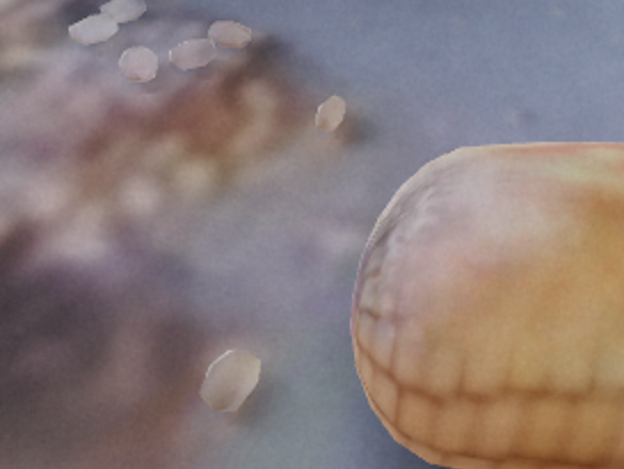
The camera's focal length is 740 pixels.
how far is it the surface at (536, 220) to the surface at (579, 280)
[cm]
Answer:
0.8 centimetres
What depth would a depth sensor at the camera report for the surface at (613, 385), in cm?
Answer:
6.9 centimetres
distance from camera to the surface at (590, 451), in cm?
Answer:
7.4 centimetres
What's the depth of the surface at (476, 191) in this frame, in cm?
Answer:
7.8 centimetres
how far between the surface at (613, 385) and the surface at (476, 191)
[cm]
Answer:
2.5 centimetres
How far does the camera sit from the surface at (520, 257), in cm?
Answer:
7.3 centimetres
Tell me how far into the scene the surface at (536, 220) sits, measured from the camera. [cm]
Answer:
7.4 centimetres
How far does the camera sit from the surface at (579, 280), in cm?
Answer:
7.0 centimetres
